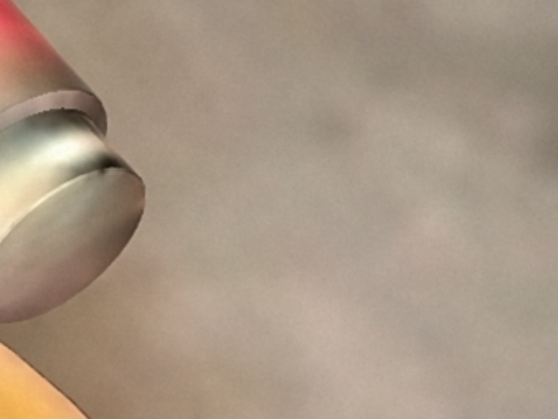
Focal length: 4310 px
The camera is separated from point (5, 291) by 486mm.
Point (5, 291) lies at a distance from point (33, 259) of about 5mm.
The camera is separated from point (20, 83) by 482mm.
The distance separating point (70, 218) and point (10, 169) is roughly 10mm.
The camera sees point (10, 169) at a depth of 478mm.
